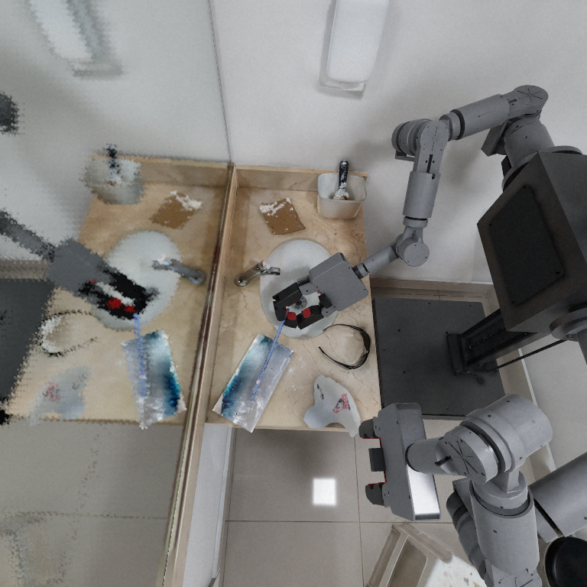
> From the camera's viewpoint, is the black safety glasses @ (x=367, y=342) closer in than the whitish plastic tub @ (x=332, y=209)?
Yes
> So which is further, the point at (x=429, y=325) or the putty knife @ (x=343, y=178)? Tell me briefly.
The farther one is the point at (x=429, y=325).
> How far is the chrome tap @ (x=244, y=277) from where the picture was taken? Round it. Tell me briefly.
I'd say 110 centimetres.
> If I drew a straight line from the putty knife @ (x=343, y=178) to the whitish plastic tub @ (x=332, y=209), how long would it be? Round it. Tell me briefly.
Close to 12 centimetres.
> I'm trying to tell which is farther from the camera, the point at (x=445, y=579) or the point at (x=93, y=556). Tell me briefly.
The point at (x=445, y=579) is deeper.
> What's the distance from my viewpoint to the point at (x=511, y=315)? Round it. Tell me briefly.
The point at (x=511, y=315) sits about 76 centimetres away.
> camera to the point at (x=88, y=157) longer than camera to the point at (x=468, y=415)?
No
> Please report the distance between the lens and the point at (x=572, y=202). Round it. Tell me briefly.
The camera is 65 centimetres from the point at (x=572, y=202).
